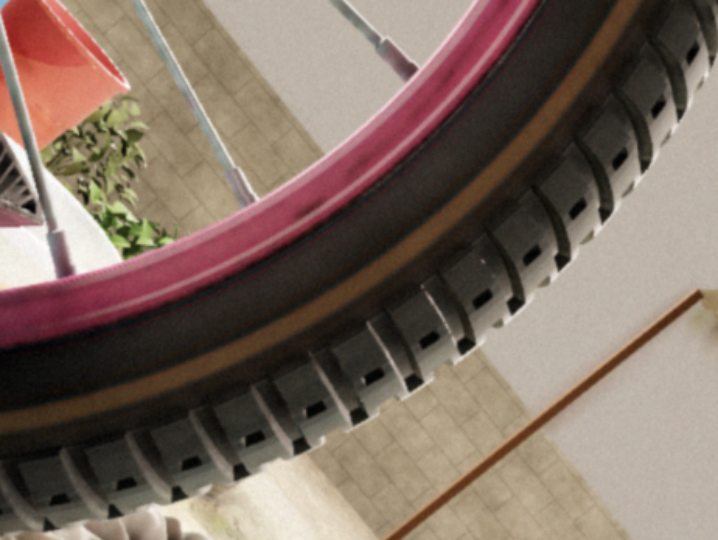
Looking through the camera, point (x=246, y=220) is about 159 mm away.
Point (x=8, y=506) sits 144 mm from the camera.
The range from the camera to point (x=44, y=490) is 144 mm.
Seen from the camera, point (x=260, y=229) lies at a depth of 158 mm.
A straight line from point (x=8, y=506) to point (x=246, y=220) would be 74 mm long.
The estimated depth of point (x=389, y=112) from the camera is 163 mm.
